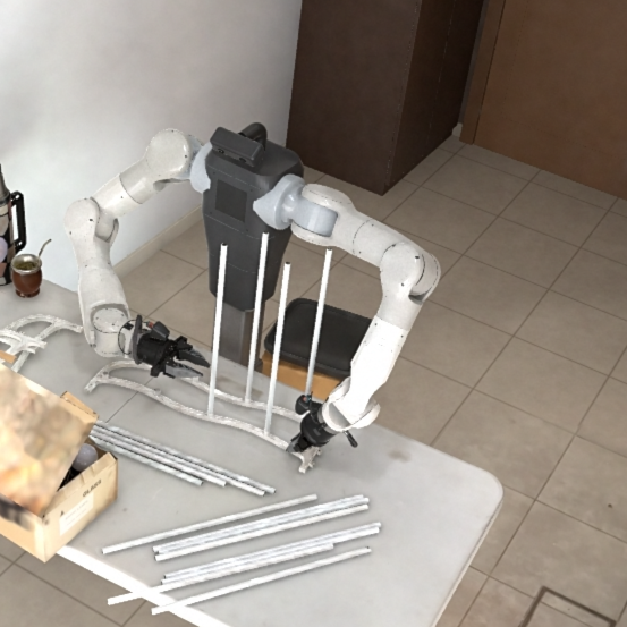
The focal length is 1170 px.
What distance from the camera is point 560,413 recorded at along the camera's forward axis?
13.327 ft

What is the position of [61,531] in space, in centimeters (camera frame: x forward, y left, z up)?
(240.3, 51.8, -44.8)

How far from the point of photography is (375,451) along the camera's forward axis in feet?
9.101

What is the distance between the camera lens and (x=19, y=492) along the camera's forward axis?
2345 millimetres

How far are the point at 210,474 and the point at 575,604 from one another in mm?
1329

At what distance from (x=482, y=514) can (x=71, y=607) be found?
3.984 ft

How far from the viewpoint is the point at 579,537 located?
11.815 ft

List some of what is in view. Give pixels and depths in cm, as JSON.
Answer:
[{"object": "white side support", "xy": [104, 379], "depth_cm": 284.9}, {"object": "box", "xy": [27, 438], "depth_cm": 236.1}, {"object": "loose white pole", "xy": [268, 557], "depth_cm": 246.6}]

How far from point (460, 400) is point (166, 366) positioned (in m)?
1.612

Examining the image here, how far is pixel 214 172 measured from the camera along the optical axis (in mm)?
2722

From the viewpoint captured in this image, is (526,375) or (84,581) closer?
(84,581)

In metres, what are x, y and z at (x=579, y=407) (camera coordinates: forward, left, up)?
(4.099, -0.932, -0.329)

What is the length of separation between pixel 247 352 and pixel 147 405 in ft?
1.136

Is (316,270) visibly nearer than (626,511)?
No

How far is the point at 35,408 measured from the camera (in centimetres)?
237.1

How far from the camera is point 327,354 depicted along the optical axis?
3.369 metres

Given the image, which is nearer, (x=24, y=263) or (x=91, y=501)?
(x=91, y=501)

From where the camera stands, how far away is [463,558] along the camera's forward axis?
2540mm
